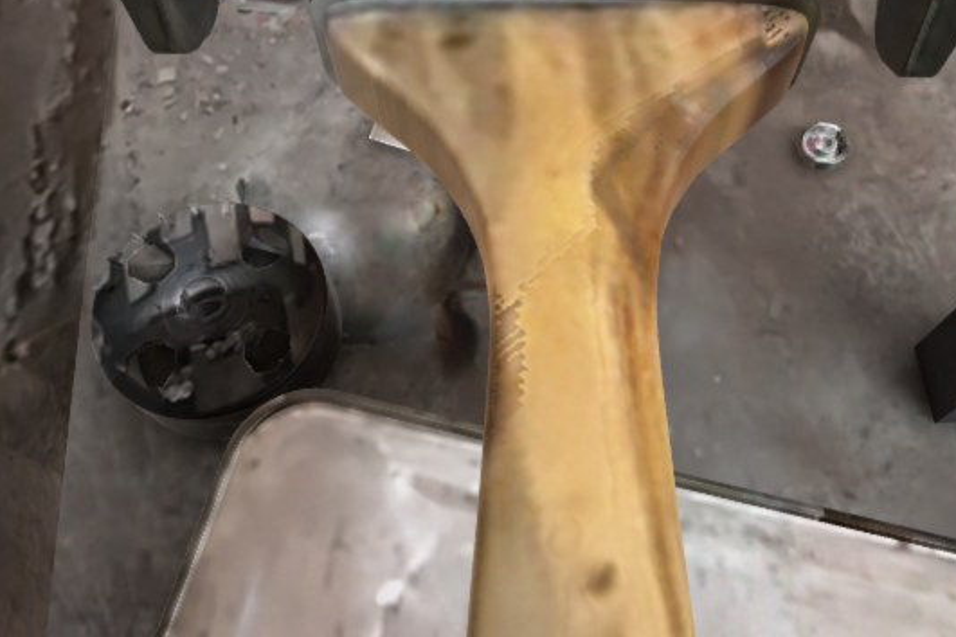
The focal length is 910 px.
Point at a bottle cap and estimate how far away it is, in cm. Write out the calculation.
Pixel: (823, 141)
Edge pixels: (801, 135), (846, 157)
Size in pixels = √((846 - 801)² + (157 - 135)²) = 50 px
Real size ≈ 2.8 cm
Depth = focal length · real size / size in pixels = 910 · 2.8 / 50 = 51.0 cm
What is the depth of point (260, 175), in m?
0.533
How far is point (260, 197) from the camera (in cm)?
52.8
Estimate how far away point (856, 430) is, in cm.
46.6
